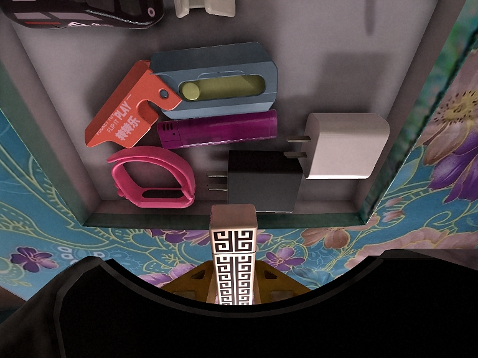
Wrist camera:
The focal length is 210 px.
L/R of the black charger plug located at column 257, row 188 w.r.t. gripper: right
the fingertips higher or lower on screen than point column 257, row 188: lower
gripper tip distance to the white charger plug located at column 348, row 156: 3.8 inches
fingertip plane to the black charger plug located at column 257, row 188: 2.2 inches
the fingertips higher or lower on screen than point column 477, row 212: lower
